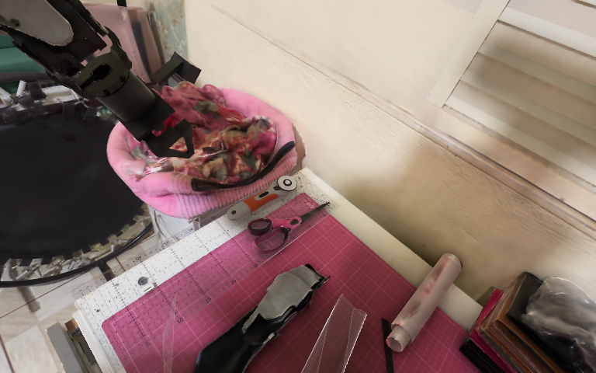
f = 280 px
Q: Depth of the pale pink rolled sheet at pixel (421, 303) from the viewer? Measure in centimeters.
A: 50.6 centimetres
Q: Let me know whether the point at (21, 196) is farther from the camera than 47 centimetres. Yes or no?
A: yes
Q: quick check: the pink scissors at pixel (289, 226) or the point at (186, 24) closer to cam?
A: the pink scissors at pixel (289, 226)
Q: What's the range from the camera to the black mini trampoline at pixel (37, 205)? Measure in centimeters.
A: 105.2 centimetres
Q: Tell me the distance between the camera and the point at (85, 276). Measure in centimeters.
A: 130.0 centimetres
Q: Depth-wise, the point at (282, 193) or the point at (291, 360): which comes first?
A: the point at (291, 360)
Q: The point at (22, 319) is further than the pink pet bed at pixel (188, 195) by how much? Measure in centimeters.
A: 51.5 centimetres
